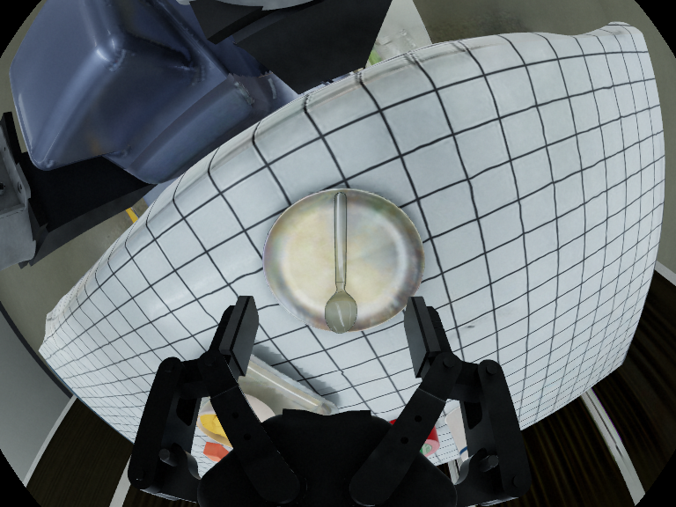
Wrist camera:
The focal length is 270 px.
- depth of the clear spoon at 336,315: 25cm.
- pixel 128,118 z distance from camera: 24cm.
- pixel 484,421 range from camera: 8cm.
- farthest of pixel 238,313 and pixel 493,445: Pixel 238,313.
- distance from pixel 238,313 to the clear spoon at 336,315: 14cm.
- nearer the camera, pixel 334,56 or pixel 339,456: Pixel 339,456.
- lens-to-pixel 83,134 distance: 18cm.
